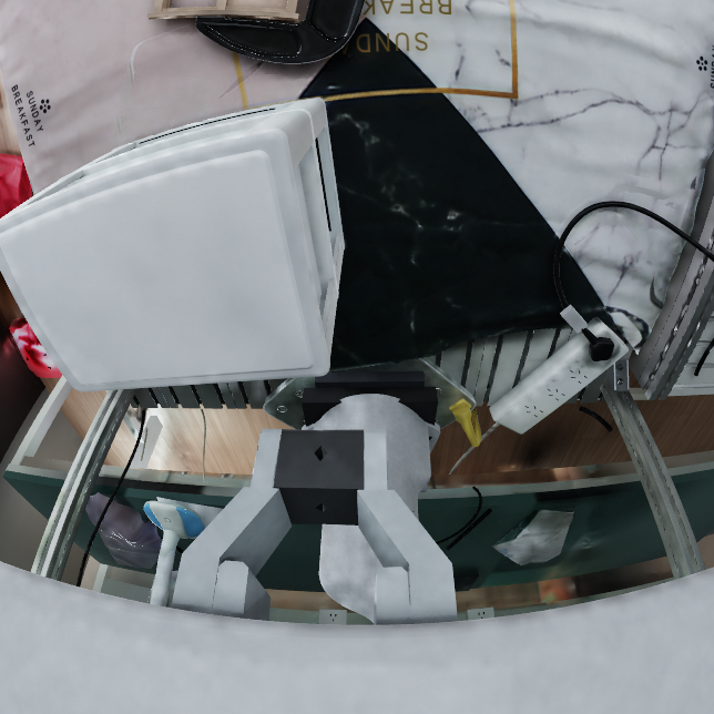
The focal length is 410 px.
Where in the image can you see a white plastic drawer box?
(236,238)

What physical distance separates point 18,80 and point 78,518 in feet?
1.76

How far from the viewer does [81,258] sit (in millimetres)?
220

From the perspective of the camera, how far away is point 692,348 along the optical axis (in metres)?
0.41

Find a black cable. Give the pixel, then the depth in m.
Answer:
[618,203], 0.366 m

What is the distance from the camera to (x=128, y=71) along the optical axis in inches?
11.69

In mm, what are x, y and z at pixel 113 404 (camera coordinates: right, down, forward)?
(-357, 65, 529)

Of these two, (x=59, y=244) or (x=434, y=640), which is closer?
(x=434, y=640)

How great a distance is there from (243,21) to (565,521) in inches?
41.75

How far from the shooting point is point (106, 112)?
32.3 centimetres

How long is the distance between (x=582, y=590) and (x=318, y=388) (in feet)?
4.34

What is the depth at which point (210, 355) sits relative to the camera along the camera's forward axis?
0.27 meters

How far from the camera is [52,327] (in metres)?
0.26

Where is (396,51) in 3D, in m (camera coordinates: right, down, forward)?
(0.033, -0.275, 0.298)

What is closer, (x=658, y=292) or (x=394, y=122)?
(x=394, y=122)

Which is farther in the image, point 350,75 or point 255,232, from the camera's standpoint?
point 350,75

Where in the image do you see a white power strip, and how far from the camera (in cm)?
(514, 406), 55.1 cm

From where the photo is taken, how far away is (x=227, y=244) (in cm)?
21.8

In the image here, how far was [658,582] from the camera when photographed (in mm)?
1028

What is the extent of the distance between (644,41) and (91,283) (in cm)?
52.8

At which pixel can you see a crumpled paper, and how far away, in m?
[538, 537], 0.843 m
